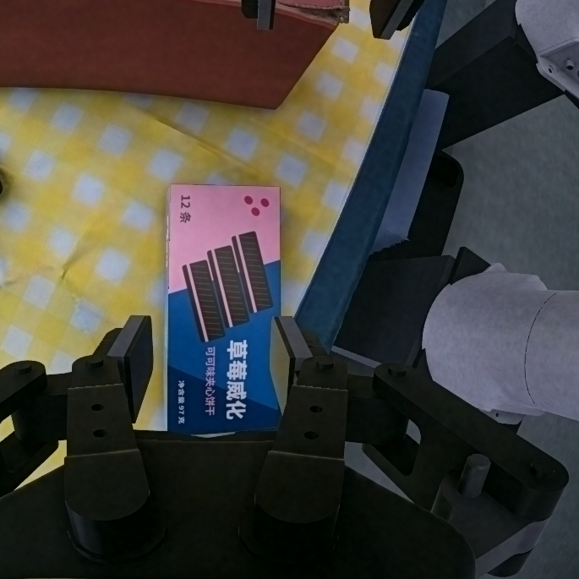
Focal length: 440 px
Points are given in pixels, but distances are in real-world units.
direct distance the point at x=28, y=414–the point at x=254, y=344: 28.4cm
the point at x=356, y=329 camera range: 61.2cm
distance from the point at x=440, y=226 to the point at x=356, y=329: 74.3cm
estimated depth of the point at x=440, y=226: 122.5cm
range to the point at x=28, y=414: 9.3cm
nearer of the point at x=252, y=392 and the point at x=118, y=357: the point at x=118, y=357
depth reading for the point at x=254, y=344: 37.4cm
the point at x=465, y=478 depth estimate: 7.5cm
